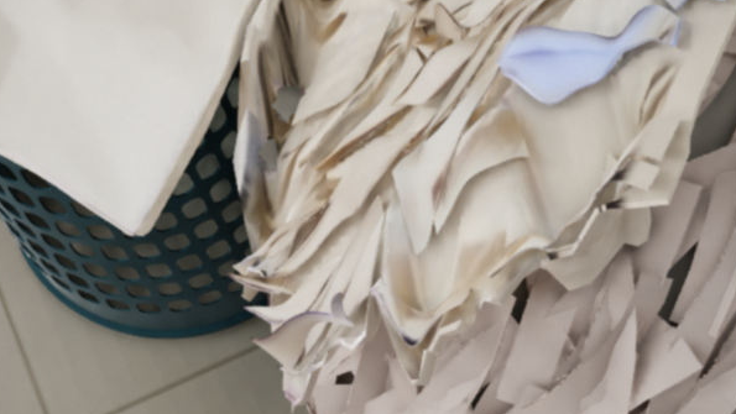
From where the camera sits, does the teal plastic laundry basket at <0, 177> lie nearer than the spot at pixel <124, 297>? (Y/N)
Y
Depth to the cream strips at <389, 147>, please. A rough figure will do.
The depth is 67 centimeters.
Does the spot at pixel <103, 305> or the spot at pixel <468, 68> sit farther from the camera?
Farther: the spot at pixel <103, 305>
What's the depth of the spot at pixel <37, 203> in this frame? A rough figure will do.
Roughly 104 centimeters.
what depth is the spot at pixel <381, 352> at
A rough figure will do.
It's roughly 71 centimeters from the lens.
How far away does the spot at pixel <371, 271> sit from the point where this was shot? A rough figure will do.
It's about 61 centimeters away.
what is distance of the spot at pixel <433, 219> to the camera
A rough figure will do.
It's roughly 60 centimeters from the lens.
